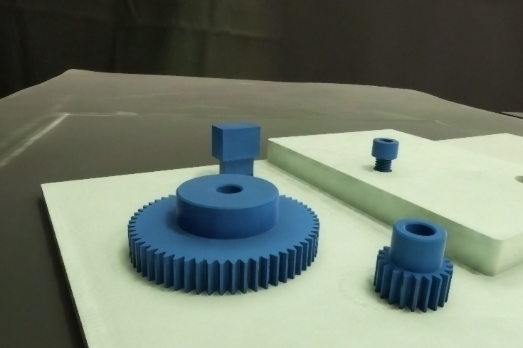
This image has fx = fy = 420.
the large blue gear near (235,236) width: 2.3 inches
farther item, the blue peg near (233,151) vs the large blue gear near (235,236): the blue peg
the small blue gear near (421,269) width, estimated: 0.9 inches
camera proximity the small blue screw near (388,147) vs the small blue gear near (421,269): the small blue gear
